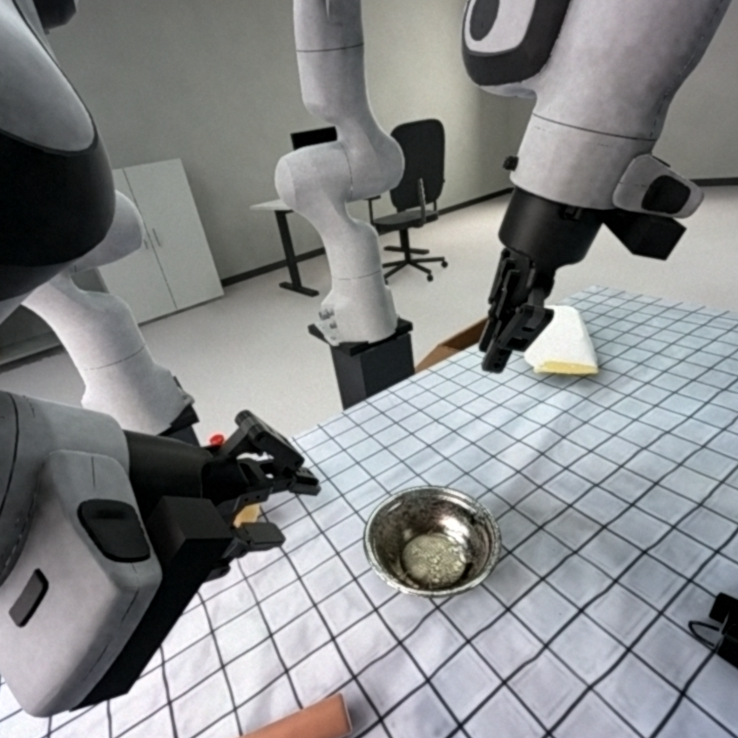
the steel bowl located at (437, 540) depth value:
45.7cm
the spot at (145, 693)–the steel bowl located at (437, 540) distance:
30.6cm
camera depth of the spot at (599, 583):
39.6cm
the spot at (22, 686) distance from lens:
14.2cm
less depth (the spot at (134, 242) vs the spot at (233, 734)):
the spot at (233, 734)
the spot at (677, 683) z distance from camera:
32.2cm
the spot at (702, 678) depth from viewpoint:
32.3cm
